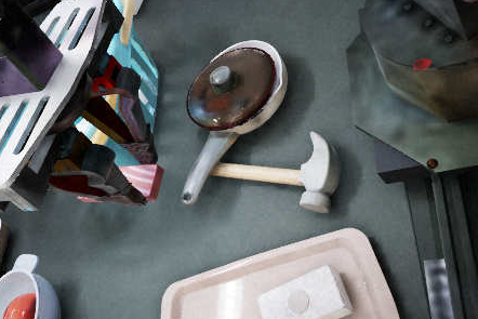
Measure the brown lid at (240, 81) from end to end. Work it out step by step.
Physical size ~ 11.2 cm
Endpoints: (191, 119), (272, 58)
Size in the image = sqrt((272 - 191)**2 + (119 - 58)**2) = 101 px
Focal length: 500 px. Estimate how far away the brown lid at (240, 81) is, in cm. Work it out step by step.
Distance from the camera = focal length * physical size / size in the image = 500 * 11.2 / 101 = 55.4 cm
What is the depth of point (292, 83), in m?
0.56
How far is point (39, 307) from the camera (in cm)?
53.6
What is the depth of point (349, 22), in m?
0.56
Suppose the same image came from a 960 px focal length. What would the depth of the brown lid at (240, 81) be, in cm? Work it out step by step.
Distance from the camera = focal length * physical size / size in the image = 960 * 11.2 / 101 = 106.5 cm
